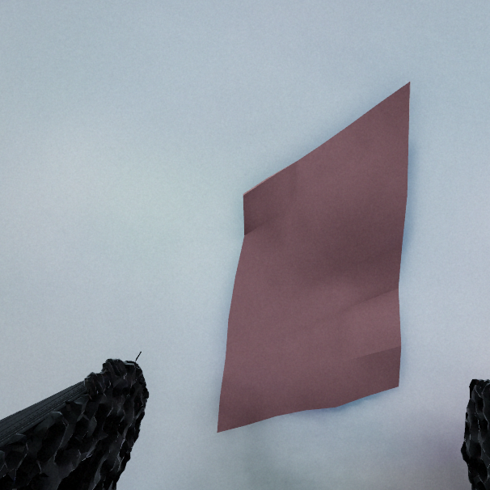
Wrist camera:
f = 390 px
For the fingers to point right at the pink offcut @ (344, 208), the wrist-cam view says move up.
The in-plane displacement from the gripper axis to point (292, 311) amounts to 1 cm to the left and 1 cm down.
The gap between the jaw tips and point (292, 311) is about 5 cm.
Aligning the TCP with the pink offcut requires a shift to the right.
